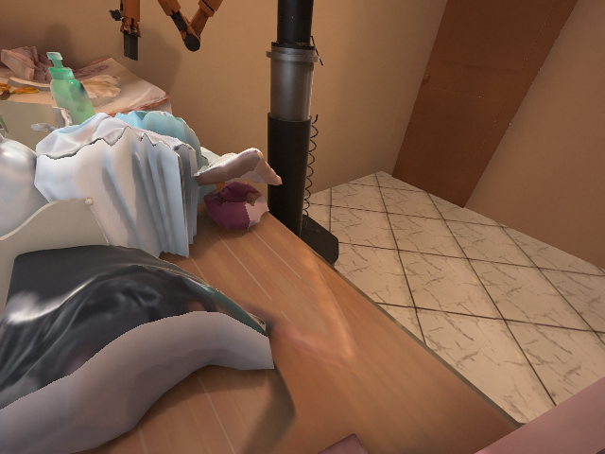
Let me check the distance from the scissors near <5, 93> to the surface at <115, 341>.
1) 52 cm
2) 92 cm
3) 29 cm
2
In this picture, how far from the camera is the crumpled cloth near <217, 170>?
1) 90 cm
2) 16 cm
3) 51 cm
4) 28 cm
4
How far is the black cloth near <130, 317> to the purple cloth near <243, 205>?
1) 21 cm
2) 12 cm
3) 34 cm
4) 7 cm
1
